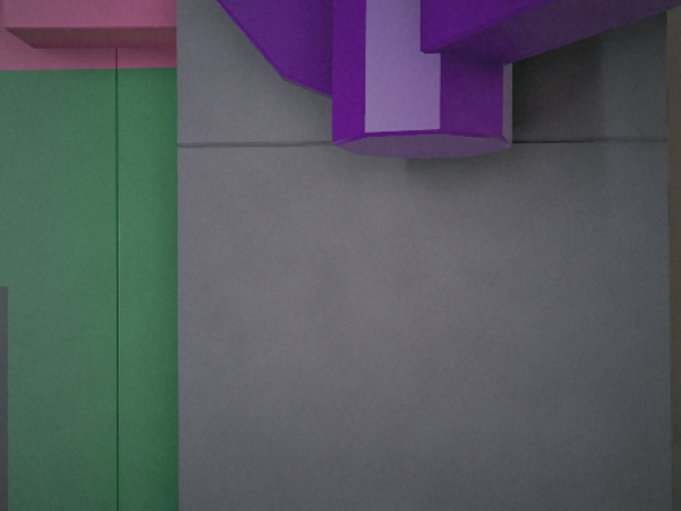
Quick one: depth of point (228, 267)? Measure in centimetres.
The depth of point (228, 267) is 8.3 centimetres.
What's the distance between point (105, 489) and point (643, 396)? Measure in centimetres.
Taking depth into account, point (105, 489) and point (643, 396) are 6.2 centimetres apart.
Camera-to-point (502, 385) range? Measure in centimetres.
The range from the camera to point (502, 385) is 8.2 centimetres.
